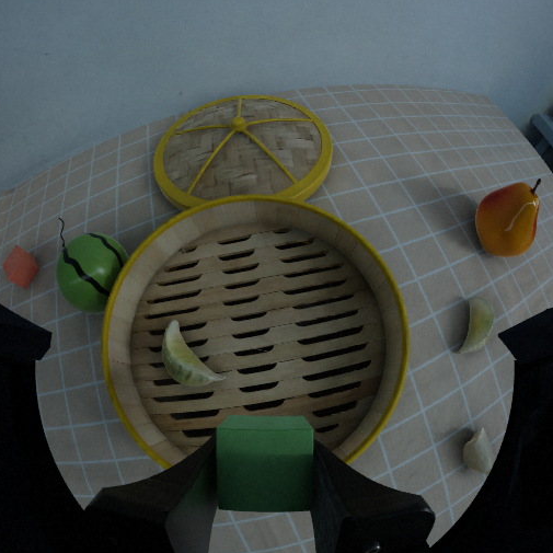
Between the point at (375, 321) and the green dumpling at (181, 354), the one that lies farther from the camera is the point at (375, 321).
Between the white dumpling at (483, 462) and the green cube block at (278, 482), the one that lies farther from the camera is the white dumpling.
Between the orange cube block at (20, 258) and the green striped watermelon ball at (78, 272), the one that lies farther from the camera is the orange cube block.
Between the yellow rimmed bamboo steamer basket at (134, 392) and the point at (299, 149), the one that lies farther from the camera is the point at (299, 149).
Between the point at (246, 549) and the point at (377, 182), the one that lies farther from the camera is the point at (377, 182).
